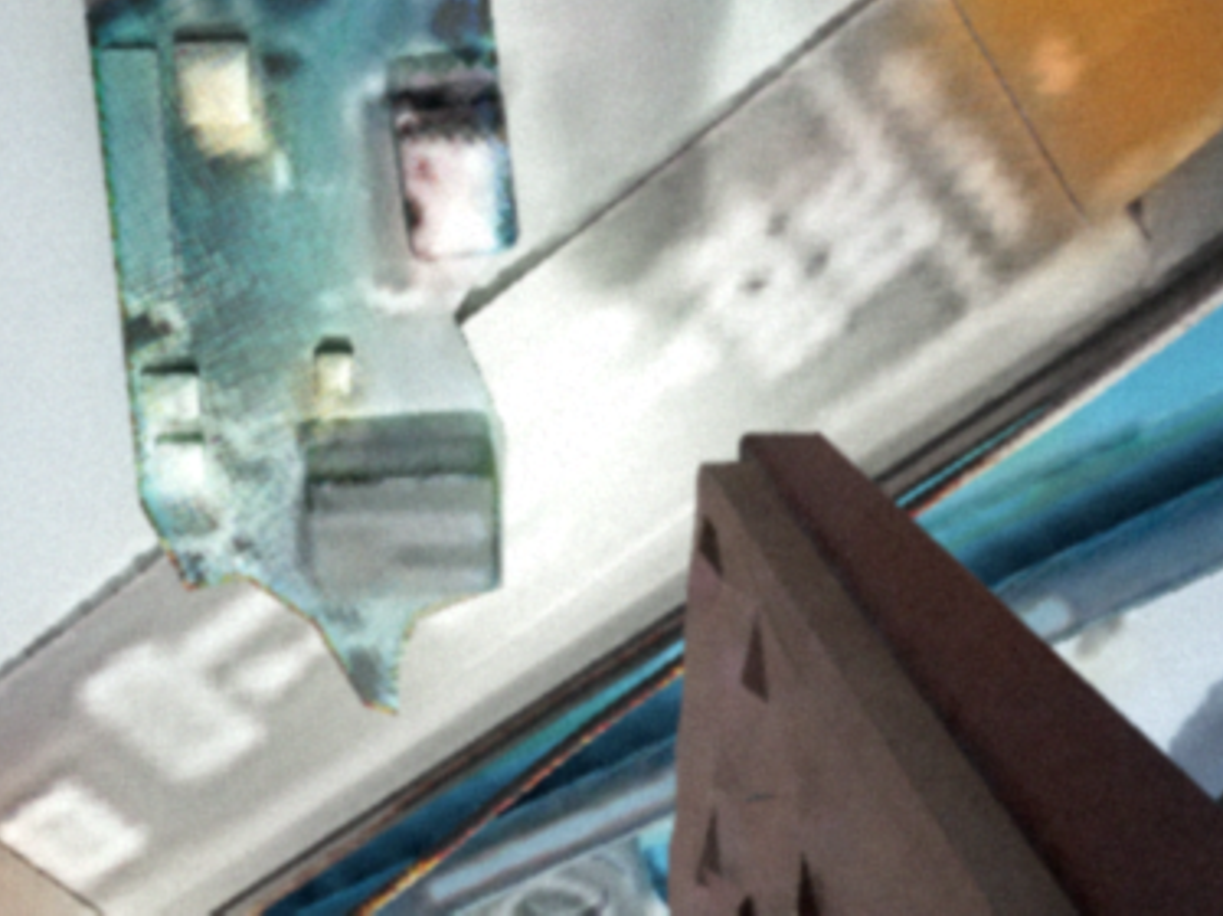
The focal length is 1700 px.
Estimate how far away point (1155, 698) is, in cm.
11.6
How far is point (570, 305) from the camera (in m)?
0.086
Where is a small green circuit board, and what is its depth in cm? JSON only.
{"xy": [250, 142], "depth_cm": 7.9}
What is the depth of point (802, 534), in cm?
6.2
